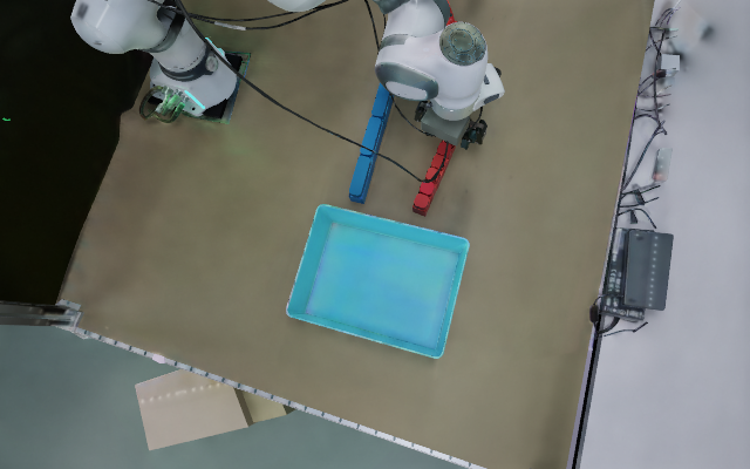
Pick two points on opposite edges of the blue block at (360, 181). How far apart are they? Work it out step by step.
Physical size ≈ 10.2 cm
Opposite edges: (355, 201), (367, 157)
Size in the image = √((367 - 355)² + (201 - 157)²) = 46 px
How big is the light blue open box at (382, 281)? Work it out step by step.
Physical size ≈ 33.3 cm
Opposite edges: (301, 261), (456, 300)
Size in the image = √((456 - 301)² + (300 - 261)²) = 160 px
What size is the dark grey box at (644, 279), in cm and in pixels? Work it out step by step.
Physical size ≈ 16.3 cm
Opposite edges: (641, 308), (650, 232)
Size in the image = √((650 - 641)² + (308 - 232)²) = 77 px
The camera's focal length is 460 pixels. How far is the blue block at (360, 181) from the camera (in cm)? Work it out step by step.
Depth = focal length × physical size / size in the image = 460 × 10.2 / 46 = 102.0 cm
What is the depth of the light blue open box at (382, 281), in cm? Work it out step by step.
Depth = focal length × physical size / size in the image = 460 × 33.3 / 160 = 95.7 cm
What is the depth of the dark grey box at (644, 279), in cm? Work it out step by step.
Depth = focal length × physical size / size in the image = 460 × 16.3 / 77 = 97.4 cm
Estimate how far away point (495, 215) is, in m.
1.030
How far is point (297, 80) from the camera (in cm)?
115.8
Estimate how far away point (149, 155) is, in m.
1.157
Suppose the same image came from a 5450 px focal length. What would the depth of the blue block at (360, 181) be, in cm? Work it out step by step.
Depth = focal length × physical size / size in the image = 5450 × 10.2 / 46 = 1208.5 cm
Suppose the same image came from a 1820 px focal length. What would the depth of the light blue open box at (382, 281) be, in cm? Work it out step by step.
Depth = focal length × physical size / size in the image = 1820 × 33.3 / 160 = 378.8 cm
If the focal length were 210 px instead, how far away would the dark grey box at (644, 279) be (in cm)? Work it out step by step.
Depth = focal length × physical size / size in the image = 210 × 16.3 / 77 = 44.5 cm
